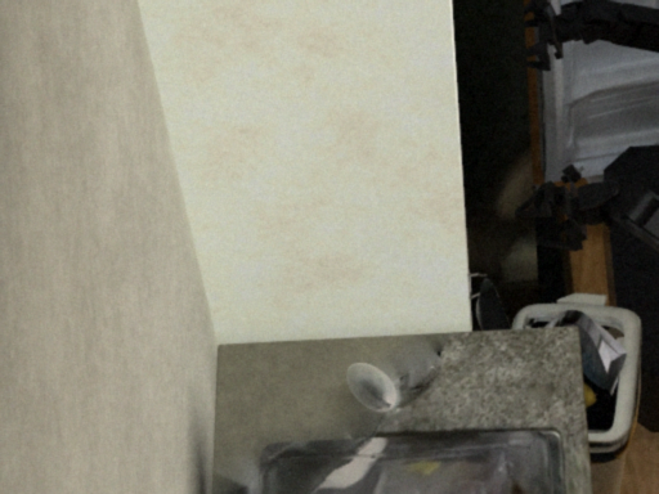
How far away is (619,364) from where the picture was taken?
4.018m

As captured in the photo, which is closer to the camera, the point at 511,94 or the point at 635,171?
the point at 511,94

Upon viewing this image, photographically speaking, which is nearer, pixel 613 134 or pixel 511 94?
pixel 511 94

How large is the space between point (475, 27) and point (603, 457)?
887 mm

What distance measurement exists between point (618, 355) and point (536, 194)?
1.151ft

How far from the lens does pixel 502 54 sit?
365.5 centimetres

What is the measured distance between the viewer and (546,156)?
15.295ft

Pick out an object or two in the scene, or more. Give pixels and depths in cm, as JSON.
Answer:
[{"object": "white packaging", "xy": [603, 355], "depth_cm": 399.6}]

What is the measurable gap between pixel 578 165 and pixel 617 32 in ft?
1.967

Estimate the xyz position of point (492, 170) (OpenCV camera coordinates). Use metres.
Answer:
(0.302, -0.142, 3.908)

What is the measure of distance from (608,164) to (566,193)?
2.744 ft

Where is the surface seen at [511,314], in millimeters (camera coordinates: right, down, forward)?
(370, 137, 4277)

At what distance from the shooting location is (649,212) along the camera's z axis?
383.5 centimetres

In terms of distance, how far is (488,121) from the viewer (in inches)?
149.47

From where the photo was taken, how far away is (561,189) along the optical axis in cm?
390.5

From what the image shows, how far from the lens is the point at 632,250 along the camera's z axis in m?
4.429

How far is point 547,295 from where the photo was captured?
4.628 metres

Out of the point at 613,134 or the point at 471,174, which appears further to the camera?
the point at 613,134
